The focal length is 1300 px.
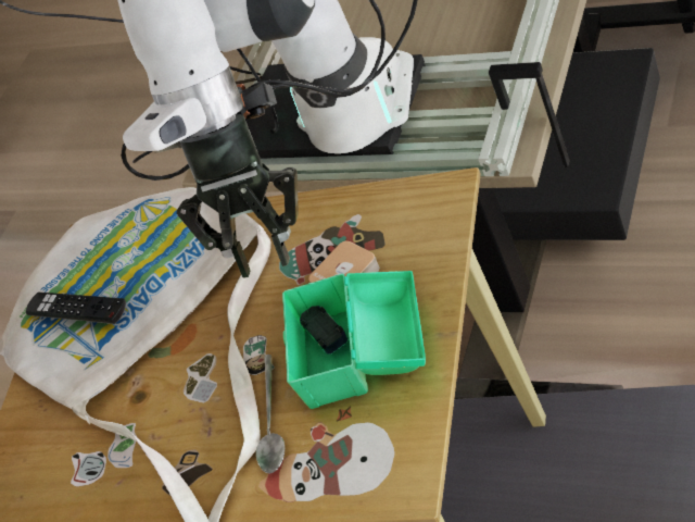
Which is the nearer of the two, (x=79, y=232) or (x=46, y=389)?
(x=46, y=389)

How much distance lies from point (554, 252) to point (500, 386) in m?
0.46

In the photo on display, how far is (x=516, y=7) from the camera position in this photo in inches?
84.97

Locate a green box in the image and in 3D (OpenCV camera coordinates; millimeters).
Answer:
[370, 331], at (27, 80, 1494)

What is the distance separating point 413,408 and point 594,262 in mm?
1389

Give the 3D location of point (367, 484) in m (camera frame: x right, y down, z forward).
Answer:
(0.021, 0.236, 1.378)

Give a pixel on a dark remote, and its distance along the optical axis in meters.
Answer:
[35, 307], 1.722 meters

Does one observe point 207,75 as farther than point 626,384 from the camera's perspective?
No

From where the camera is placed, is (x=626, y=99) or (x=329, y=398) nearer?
(x=329, y=398)

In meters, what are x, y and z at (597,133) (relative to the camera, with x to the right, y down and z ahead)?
(0.521, -0.266, 2.712)

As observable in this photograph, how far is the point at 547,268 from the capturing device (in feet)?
9.06

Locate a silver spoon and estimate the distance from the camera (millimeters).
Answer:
(273, 451), 1448 millimeters

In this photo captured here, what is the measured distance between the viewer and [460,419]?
204.7 centimetres

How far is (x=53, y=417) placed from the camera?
160.4cm

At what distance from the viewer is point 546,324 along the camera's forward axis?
8.742ft

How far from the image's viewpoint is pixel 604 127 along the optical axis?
2715mm

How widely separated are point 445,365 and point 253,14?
0.44 metres

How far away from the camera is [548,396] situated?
79.42 inches

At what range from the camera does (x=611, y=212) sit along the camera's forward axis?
2.57 meters

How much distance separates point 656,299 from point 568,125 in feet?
1.38

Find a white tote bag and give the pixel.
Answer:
(150,266)
